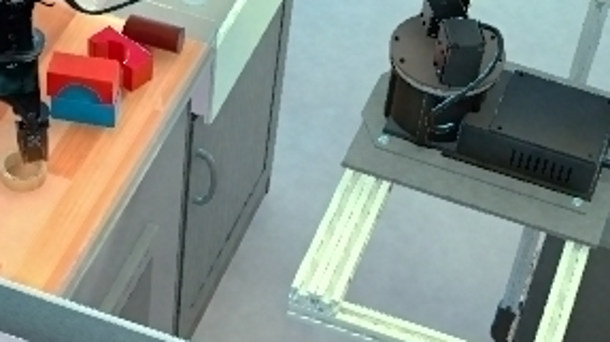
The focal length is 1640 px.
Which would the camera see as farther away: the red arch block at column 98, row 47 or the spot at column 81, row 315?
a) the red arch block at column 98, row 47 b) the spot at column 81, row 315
a
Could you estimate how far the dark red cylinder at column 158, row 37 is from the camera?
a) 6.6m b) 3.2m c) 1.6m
c
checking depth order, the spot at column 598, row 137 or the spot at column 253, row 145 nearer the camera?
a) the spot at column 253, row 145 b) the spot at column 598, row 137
b
